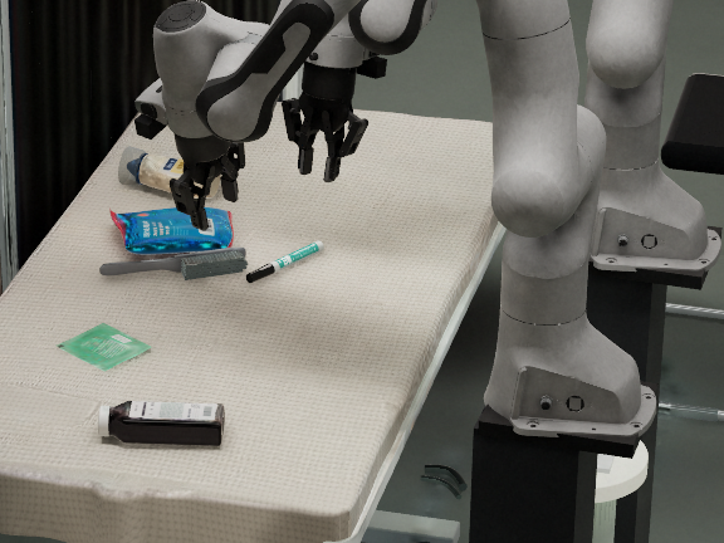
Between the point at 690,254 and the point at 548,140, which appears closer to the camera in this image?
the point at 548,140

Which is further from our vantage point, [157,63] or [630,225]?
[630,225]

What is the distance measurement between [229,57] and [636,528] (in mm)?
1060

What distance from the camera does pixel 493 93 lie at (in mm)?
3665

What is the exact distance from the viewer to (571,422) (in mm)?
3800

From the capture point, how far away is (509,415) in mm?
3809

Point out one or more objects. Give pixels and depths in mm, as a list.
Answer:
- green flat packet (94,348): 3992 mm
- grey brush (189,262): 4188 mm
- brown bottle (186,427): 3755 mm

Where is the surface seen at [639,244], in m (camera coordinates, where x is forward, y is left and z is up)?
(4.224, -0.396, 0.039)

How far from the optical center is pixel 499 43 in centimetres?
361.5

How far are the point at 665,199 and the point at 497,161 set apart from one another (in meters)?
0.623

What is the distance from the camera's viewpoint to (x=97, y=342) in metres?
4.006

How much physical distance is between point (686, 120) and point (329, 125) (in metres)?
1.236

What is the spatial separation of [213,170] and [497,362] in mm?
495

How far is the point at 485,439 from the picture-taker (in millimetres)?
3835

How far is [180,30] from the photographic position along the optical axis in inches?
151.66

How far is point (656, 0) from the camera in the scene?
405.9 cm

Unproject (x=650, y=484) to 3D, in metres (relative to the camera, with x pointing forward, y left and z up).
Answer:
(4.513, -0.440, -0.325)

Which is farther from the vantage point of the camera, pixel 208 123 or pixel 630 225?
pixel 630 225
